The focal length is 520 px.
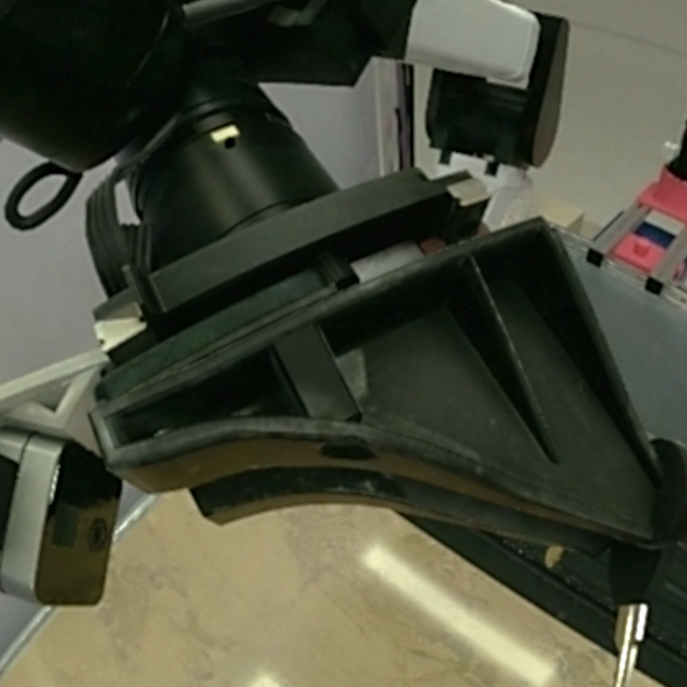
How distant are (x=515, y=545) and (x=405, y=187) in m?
0.478

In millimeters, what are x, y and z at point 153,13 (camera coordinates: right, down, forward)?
(-52, -86, 112)

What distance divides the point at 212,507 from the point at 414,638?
0.405 m

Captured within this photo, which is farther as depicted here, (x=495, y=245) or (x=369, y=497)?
(x=369, y=497)

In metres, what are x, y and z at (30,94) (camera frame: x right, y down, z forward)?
(-0.076, -0.062, 0.101)

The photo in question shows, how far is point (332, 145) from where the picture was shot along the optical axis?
0.671 meters

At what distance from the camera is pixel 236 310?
95mm

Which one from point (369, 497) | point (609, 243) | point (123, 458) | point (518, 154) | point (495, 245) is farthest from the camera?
point (609, 243)

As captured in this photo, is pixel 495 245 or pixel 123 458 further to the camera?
pixel 495 245

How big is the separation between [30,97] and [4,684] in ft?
2.199

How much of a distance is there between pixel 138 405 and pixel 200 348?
15 mm

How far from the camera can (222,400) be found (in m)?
0.099

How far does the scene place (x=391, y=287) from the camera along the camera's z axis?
99 mm

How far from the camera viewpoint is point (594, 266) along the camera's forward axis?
0.796 m

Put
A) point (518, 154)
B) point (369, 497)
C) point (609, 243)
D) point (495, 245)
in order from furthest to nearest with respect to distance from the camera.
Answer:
point (609, 243) → point (518, 154) → point (369, 497) → point (495, 245)

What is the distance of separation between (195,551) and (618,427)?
0.542 metres

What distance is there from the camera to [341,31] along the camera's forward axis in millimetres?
153

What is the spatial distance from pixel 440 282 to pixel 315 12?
0.333 ft

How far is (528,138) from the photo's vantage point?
345mm

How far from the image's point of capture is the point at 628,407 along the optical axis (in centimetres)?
10.5

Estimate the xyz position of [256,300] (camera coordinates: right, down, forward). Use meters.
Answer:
(-0.016, -0.008, 0.096)

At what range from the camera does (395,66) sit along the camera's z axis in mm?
618

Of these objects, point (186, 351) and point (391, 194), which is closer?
point (186, 351)
